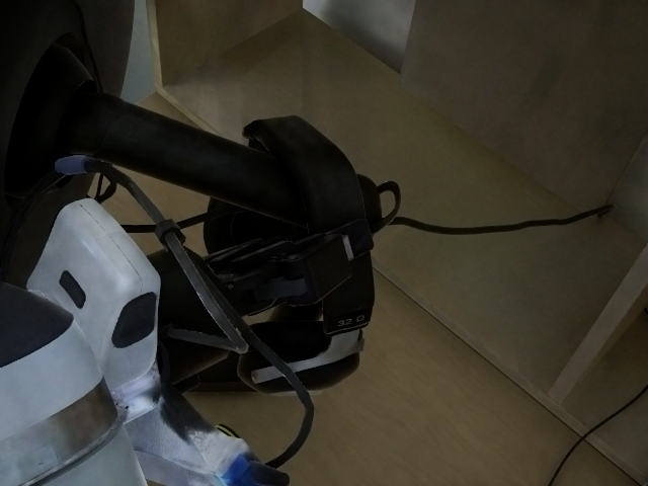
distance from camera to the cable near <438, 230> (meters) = 0.664
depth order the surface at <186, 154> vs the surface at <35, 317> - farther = surface at <186, 154>
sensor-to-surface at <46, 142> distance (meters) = 0.514
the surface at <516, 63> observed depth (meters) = 0.915
